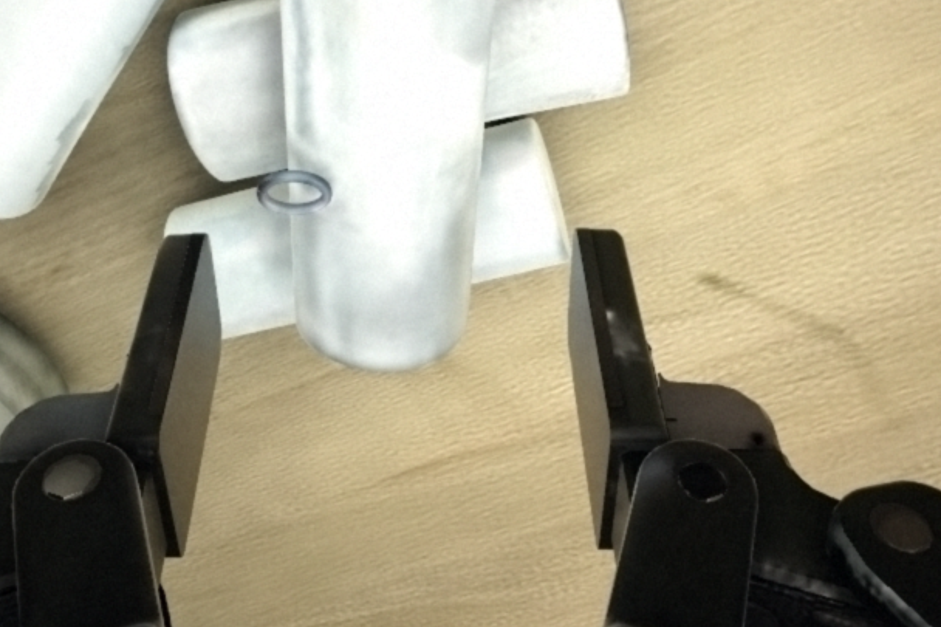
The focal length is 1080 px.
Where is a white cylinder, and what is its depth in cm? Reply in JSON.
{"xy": [350, 47], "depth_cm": 15.4}
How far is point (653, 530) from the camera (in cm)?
10.3
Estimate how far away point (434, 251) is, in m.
0.176
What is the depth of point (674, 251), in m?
0.250
